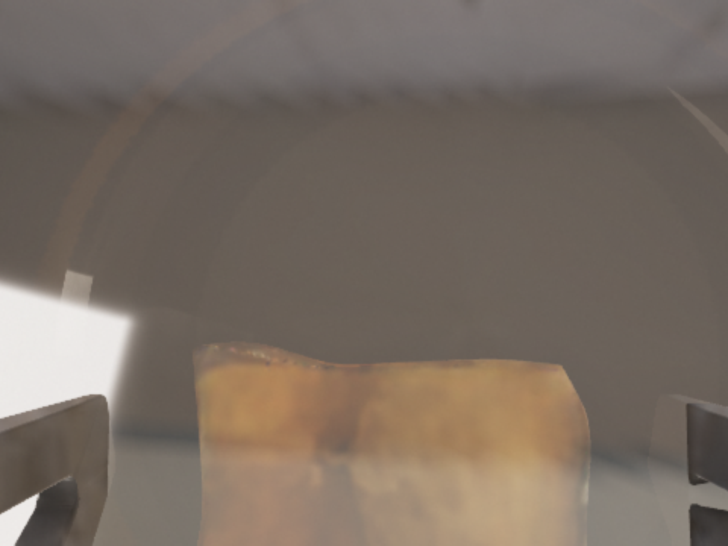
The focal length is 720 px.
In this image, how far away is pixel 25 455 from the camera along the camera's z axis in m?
0.090

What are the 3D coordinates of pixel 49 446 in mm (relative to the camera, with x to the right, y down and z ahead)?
(-42, 23, 96)

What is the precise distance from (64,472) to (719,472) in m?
0.089

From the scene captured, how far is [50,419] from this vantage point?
0.097 m

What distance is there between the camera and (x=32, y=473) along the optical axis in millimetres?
92

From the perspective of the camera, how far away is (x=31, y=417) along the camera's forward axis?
0.095 m

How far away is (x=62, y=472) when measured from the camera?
100 mm

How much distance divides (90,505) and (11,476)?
25 millimetres

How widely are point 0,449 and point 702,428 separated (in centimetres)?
9.1

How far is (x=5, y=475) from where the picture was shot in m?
0.086

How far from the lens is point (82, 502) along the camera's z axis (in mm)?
107

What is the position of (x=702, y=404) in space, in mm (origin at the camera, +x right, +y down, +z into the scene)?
(49, 19, 104)

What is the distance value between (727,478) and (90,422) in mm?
90

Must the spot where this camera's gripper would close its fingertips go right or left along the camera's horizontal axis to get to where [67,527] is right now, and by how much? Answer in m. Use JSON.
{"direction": "left", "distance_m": 0.045}

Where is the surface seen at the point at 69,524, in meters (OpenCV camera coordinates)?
(-0.042, 0.036, 0.103)

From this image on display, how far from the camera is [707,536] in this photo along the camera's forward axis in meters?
0.100

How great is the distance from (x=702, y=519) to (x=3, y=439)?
94 mm

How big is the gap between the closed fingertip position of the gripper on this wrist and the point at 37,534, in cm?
5.3

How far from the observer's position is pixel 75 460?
0.104 m

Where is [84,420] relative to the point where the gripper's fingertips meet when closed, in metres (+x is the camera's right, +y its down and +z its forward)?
(-0.044, -0.004, -0.011)
